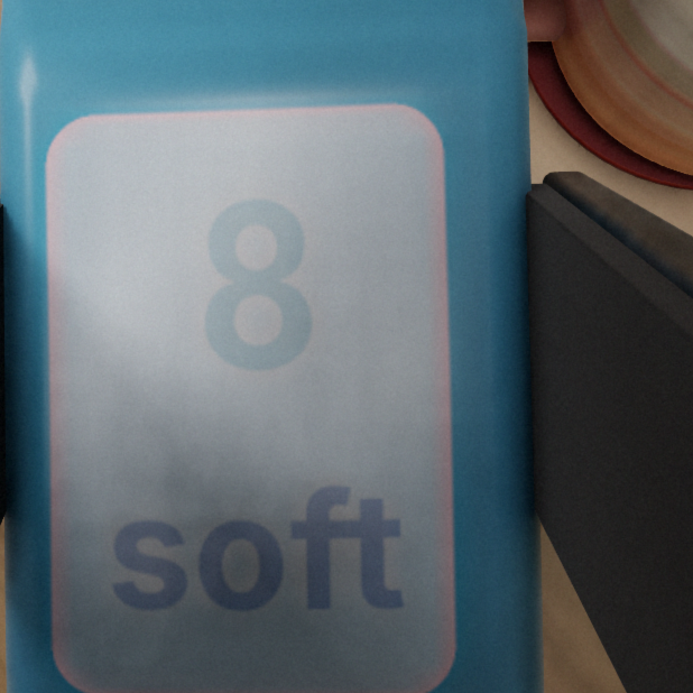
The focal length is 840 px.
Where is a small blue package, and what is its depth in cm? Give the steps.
Position in the image: (347, 240)
Edges: (4, 330), (529, 319)
Span in the image = √((529 - 4)² + (330 - 319)²) = 525 px
True span ≈ 5.0 cm
Depth = focal length × true span / span in the image = 840 × 5.0 / 525 = 8.0 cm
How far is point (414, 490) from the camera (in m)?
0.079
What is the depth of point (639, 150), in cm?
18.3
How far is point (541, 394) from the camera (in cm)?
7.8
